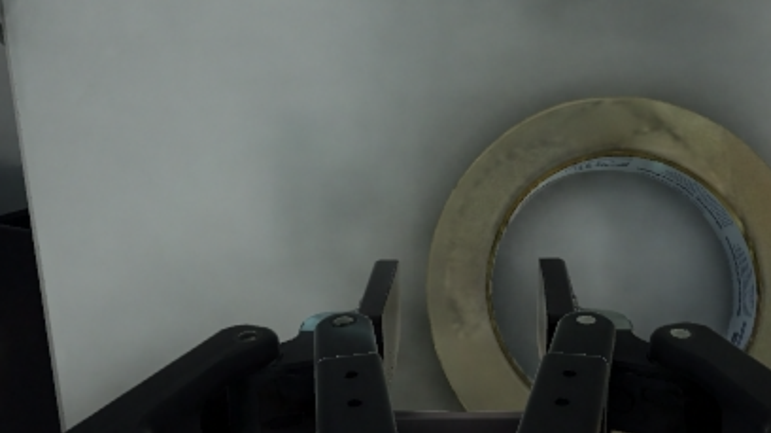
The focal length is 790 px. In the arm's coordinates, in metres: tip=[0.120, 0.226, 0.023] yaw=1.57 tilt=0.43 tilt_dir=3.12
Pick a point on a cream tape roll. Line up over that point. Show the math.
Cream tape roll: at (475, 373)
Where the gripper would land: (472, 294)
Gap right in the image ≈ 0.001 m
Gap up in the image ≈ -0.023 m
Image right, in the arm's axes = (cos(yaw), sin(yaw)) = (cos(1.57), sin(1.57)) = (0.001, 1.000)
Image up, in the arm's axes = (-sin(yaw), cos(yaw)) = (-1.000, 0.001)
Move = gap right * image right + gap up * image up = 0.001 * (0.001, 1.000) + (-0.023) * (-1.000, 0.001) = (0.023, 0.001) m
Target = tip + move = (0.120, 0.226) + (0.023, 0.001) = (0.143, 0.227) m
Length of the move = sqrt(0.023^2 + 0.001^2) = 0.023 m
Lined up already (within 0.02 m)? 0.023 >= 0.02, so no
